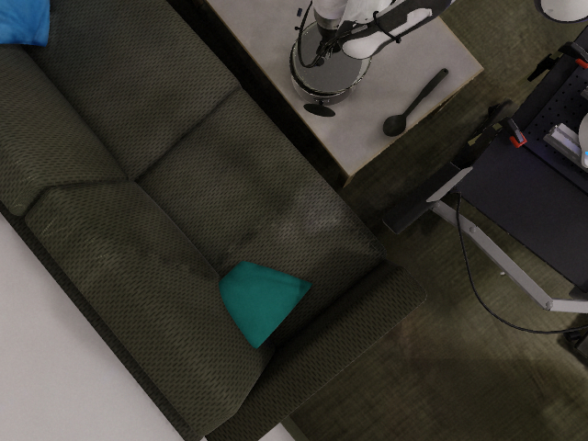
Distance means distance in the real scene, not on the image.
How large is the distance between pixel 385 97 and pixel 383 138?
5.29 inches

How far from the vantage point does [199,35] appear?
1786 mm

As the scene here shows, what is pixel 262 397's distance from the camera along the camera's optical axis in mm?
1119

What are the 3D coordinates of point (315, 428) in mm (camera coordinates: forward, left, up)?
(1713, -95, -920)

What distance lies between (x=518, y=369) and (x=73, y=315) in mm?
1715

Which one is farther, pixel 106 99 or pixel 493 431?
pixel 493 431

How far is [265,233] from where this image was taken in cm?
129.3

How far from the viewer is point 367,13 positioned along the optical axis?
77.0cm

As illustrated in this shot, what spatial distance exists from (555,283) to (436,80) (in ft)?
3.46

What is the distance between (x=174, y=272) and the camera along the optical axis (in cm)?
112.2

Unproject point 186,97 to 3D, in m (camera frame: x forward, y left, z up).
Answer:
(1.339, 0.370, 0.424)

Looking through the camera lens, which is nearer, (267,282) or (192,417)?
(192,417)

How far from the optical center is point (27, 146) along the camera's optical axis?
3.481 feet

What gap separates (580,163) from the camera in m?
0.92

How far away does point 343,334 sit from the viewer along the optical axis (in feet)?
3.63

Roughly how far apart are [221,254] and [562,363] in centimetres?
150.9

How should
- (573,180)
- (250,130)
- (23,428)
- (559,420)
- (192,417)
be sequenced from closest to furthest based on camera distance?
(23,428)
(573,180)
(192,417)
(250,130)
(559,420)
